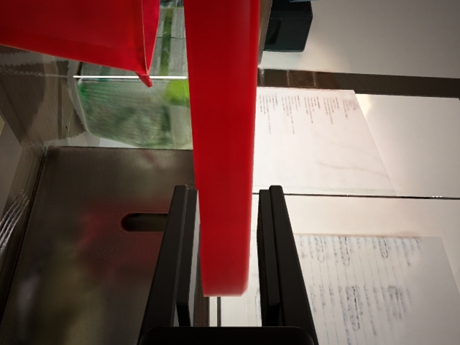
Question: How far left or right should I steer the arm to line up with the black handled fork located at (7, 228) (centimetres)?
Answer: left by 18.0 cm

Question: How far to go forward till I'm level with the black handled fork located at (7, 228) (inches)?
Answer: 5.4 in

